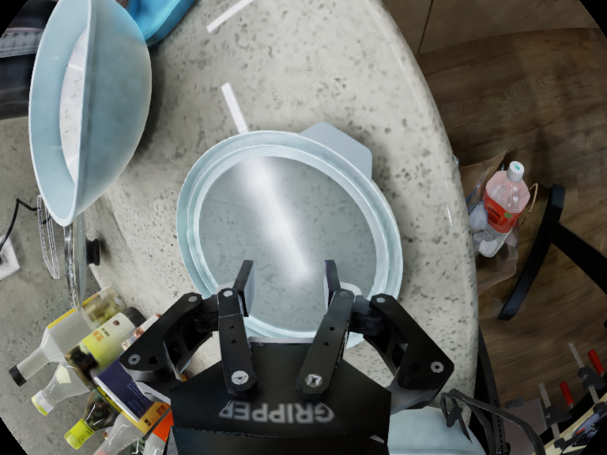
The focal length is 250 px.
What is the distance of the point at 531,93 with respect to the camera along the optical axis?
578 millimetres

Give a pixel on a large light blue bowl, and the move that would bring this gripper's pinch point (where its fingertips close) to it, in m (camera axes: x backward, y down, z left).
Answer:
[103,127], offset (0.064, -0.092, 0.114)

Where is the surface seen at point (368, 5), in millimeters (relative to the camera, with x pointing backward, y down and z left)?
(-105, -137, -40)

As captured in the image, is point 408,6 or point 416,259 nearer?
point 416,259

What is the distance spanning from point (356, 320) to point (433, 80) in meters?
0.976

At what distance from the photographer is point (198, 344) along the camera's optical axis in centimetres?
11.6

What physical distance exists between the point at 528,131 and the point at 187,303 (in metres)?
1.178

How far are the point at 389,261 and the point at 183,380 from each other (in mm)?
398

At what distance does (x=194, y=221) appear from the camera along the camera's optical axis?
0.204 metres

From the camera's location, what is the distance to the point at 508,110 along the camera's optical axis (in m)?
0.651

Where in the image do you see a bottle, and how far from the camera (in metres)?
[501, 207], 0.358 metres

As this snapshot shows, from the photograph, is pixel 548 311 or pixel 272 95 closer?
pixel 272 95

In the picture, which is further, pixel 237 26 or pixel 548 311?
pixel 548 311

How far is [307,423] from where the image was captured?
0.203 ft

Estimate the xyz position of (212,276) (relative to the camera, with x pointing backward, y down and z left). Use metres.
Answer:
(-0.221, 0.047, 0.087)

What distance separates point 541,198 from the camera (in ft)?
2.295

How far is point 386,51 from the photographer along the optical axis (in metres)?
0.114

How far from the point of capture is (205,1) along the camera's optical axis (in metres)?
0.131

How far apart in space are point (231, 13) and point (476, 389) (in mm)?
726
